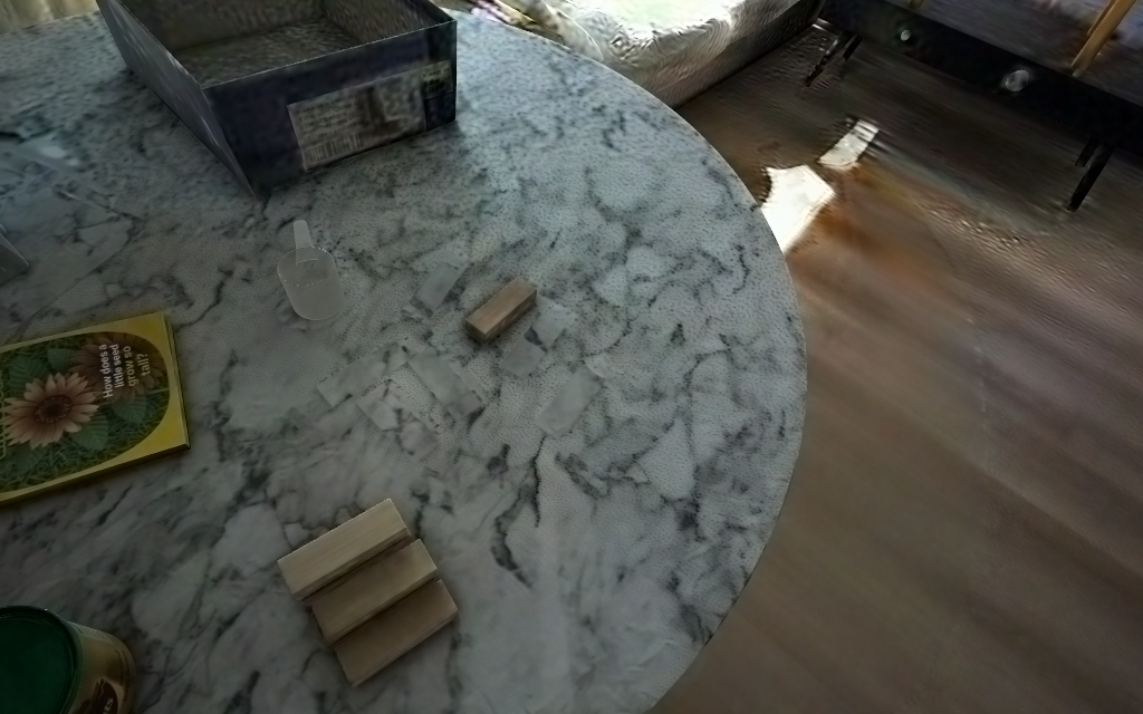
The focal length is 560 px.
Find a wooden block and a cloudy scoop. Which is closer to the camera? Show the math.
Wooden block: pixel (335, 561), depth ≈ 35.1 cm
Cloudy scoop: pixel (303, 266), depth ≈ 50.6 cm
Depths: 35.1 < 50.6
Closer: wooden block
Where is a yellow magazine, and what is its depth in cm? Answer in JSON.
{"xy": [96, 423], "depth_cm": 41.7}
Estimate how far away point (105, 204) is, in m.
0.55
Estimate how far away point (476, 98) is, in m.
0.74
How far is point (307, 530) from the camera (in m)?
0.41
